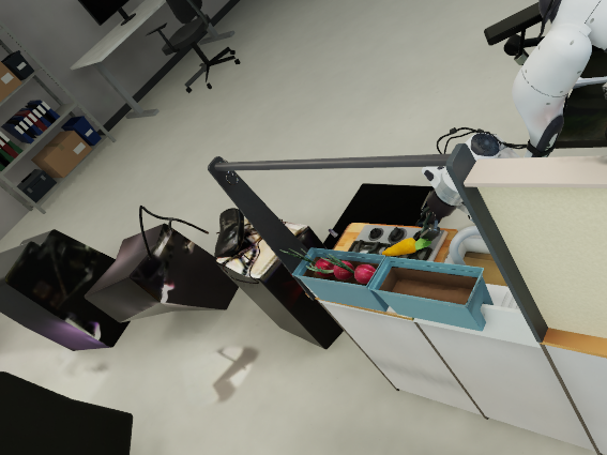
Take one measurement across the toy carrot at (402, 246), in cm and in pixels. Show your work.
Actual size ~ 13.6 cm
Edges: (382, 252), (429, 240)
Size in the image = sqrt((429 - 382)**2 + (252 - 240)**2) = 49 px
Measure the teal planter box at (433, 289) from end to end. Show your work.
Actual size ~ 27.5 cm
Edges: (373, 278), (492, 301)
Size in the image = sqrt((492 - 373)**2 + (301 - 278)**2) = 121 px
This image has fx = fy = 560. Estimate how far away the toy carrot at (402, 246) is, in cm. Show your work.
Distance from the camera = focal length * actual size / size in the image = 560 * 13.6 / 49 = 155.4 cm
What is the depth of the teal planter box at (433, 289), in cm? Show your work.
Distance from the camera = focal length * actual size / size in the image = 560 * 27.5 / 121 = 127.3 cm
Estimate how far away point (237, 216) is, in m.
2.22
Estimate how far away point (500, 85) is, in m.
2.92
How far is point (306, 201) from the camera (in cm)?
312.7
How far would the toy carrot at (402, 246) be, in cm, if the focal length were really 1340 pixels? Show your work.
Distance from the camera = focal length * actual size / size in the image = 1340 * 13.6 / 49 = 371.9 cm
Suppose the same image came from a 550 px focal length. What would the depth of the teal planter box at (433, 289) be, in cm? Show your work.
Distance from the camera = focal length * actual size / size in the image = 550 * 27.5 / 121 = 125.0 cm
